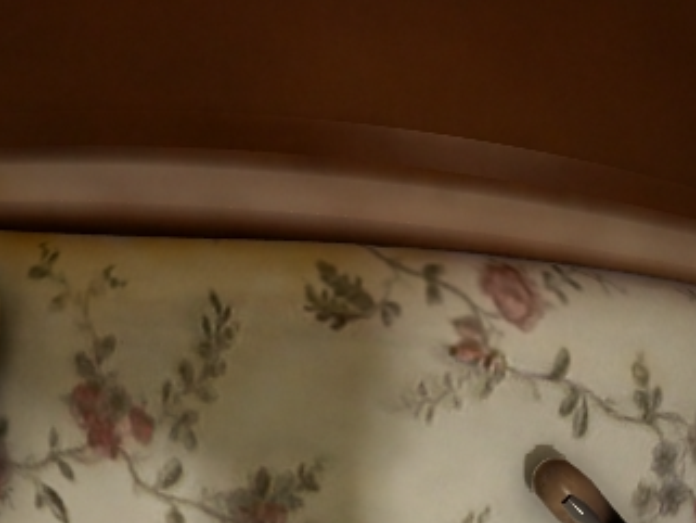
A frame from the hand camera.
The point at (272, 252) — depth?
18.1 centimeters, roughly.
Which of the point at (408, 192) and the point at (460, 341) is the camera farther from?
That's the point at (460, 341).
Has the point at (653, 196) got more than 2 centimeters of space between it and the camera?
yes
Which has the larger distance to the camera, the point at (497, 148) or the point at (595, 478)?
The point at (595, 478) is more distant.
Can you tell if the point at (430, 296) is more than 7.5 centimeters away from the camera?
yes
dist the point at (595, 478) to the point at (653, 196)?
Best guess: 15.9 centimeters.
